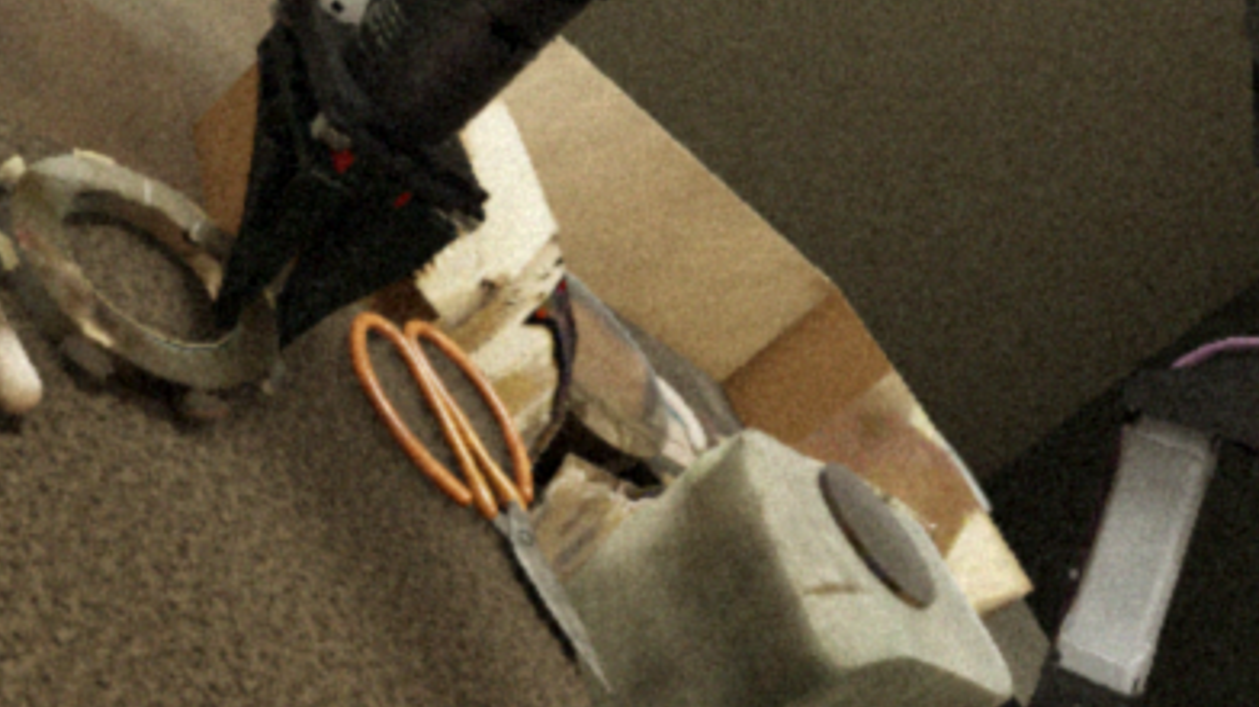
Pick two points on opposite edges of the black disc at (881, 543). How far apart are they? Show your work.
Real size ≈ 8.8 cm
Opposite edges: (824, 466), (929, 607)
Size in the image = √((929 - 824)² + (607 - 466)²) = 176 px
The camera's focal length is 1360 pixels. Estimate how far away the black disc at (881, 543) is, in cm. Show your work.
Distance = focal length · real size / size in the image = 1360 · 8.8 / 176 = 68.0 cm
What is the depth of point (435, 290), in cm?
70.4
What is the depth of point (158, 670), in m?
0.389
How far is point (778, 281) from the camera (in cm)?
133.6
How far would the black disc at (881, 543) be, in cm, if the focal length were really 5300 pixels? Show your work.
Distance = focal length · real size / size in the image = 5300 · 8.8 / 176 = 265.0 cm
